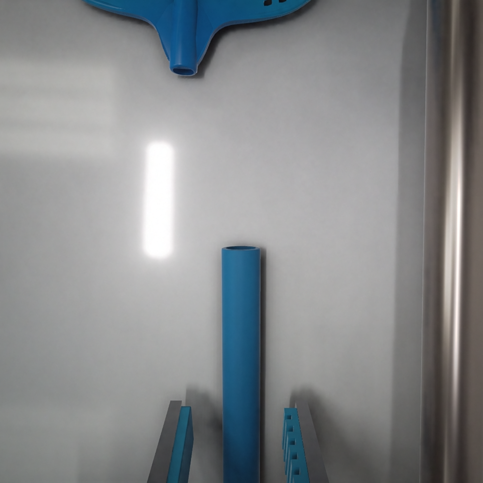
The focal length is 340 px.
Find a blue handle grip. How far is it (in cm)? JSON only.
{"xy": [241, 292], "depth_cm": 10.2}
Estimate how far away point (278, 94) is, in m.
0.11
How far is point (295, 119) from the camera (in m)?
0.11
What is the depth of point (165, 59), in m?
0.11
